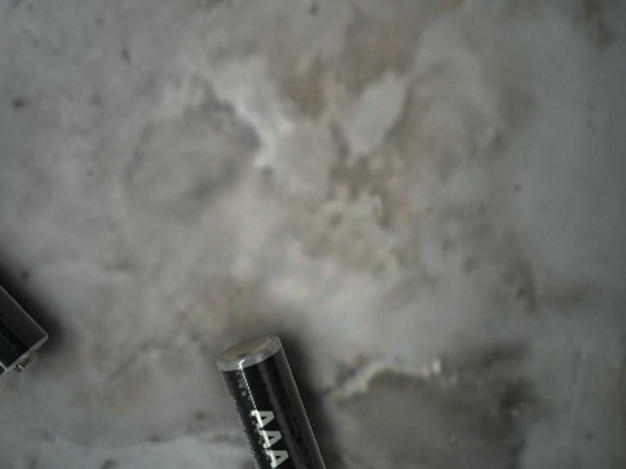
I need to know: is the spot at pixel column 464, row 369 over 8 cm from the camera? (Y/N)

Y

